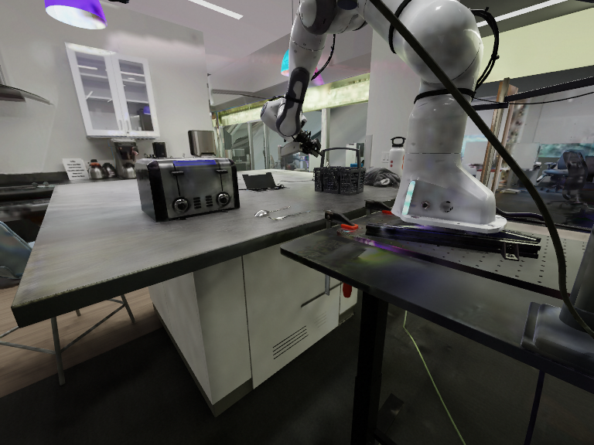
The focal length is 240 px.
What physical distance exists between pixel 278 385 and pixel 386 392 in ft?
1.778

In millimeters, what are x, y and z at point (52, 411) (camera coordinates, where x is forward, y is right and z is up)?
(1151, -1153, -891)

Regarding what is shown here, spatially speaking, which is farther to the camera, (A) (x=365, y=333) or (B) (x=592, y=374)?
(A) (x=365, y=333)

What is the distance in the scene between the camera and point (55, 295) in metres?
0.379

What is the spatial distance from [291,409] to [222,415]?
321mm

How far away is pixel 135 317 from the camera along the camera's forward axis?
1.789 metres

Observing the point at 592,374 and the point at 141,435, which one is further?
the point at 141,435

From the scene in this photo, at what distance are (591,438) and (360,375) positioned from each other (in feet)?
3.709

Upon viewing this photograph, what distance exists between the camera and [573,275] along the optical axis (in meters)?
0.378

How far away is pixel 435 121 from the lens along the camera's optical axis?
480 millimetres

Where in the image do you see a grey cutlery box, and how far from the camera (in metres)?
(347, 185), 1.128 metres

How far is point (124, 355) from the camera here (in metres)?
1.459

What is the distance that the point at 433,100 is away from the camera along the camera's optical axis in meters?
0.513

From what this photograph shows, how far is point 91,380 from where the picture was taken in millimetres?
1304

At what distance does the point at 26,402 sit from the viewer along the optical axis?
1191mm

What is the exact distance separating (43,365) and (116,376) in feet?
1.558

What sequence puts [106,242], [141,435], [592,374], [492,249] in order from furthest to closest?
1. [141,435]
2. [106,242]
3. [492,249]
4. [592,374]

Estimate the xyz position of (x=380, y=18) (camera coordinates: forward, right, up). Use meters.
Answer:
(0.508, 0.174, 0.425)
